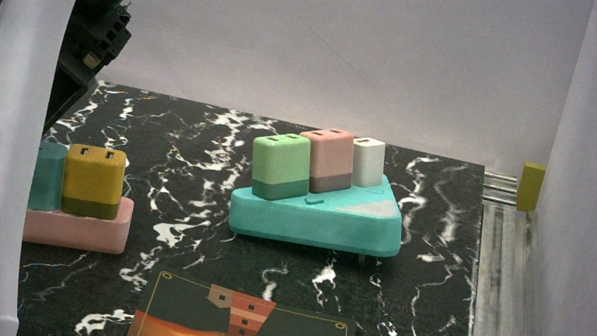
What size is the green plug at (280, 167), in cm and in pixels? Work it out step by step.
Real size ≈ 5.2 cm
Edges: (280, 199), (282, 134)
Size in the image = √((282 - 280)² + (199 - 134)²) = 65 px
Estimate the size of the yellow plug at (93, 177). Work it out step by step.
Real size ≈ 5.0 cm
Edges: (88, 216), (97, 147)
Size in the image = √((97 - 88)² + (216 - 147)²) = 70 px
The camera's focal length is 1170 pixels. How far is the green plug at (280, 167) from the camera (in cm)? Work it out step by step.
Distance = focal length · real size / size in the image = 1170 · 5.2 / 65 = 93.6 cm
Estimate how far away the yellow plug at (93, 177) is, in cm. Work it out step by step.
Distance = focal length · real size / size in the image = 1170 · 5.0 / 70 = 83.6 cm
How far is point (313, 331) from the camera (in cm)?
78.3
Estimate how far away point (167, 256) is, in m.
0.863
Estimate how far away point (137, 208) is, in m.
0.928
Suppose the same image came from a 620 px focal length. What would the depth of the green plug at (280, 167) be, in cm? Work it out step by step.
Distance = focal length · real size / size in the image = 620 · 5.2 / 65 = 49.6 cm
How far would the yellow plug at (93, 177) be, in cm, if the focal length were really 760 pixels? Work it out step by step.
Distance = focal length · real size / size in the image = 760 · 5.0 / 70 = 54.3 cm
